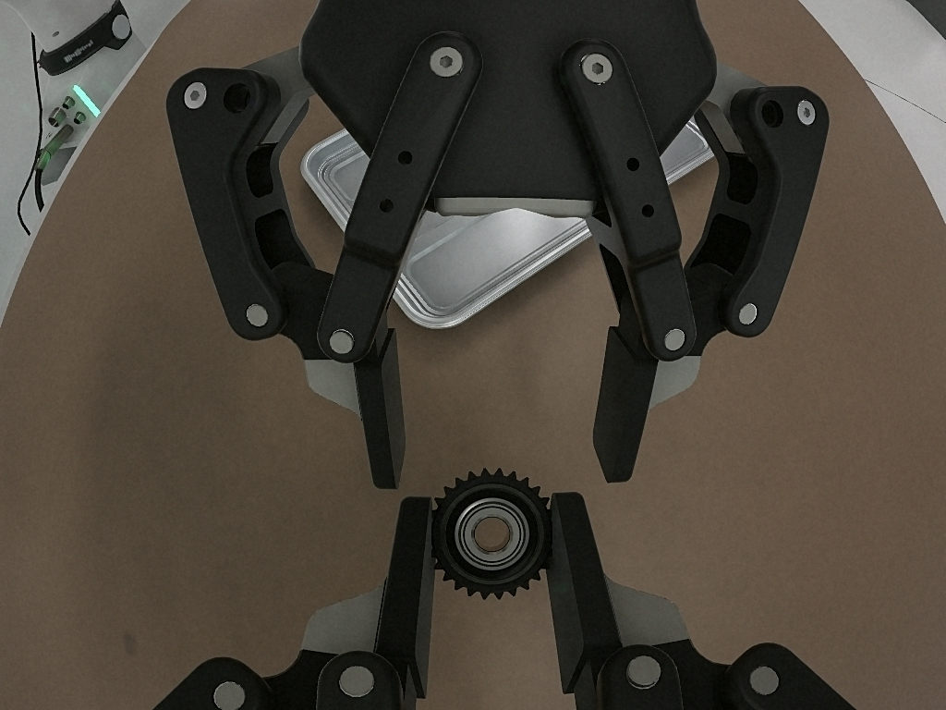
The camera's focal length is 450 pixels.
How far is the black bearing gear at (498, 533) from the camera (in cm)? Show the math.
Real size ≈ 2.5 cm
Opposite edges: (431, 533), (552, 533)
Size in the image = 552 - 431 = 121 px
Depth = focal length * real size / size in the image = 450 * 2.5 / 121 = 9.3 cm
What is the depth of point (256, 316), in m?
0.087
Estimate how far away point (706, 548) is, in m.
0.170
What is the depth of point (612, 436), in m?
0.112
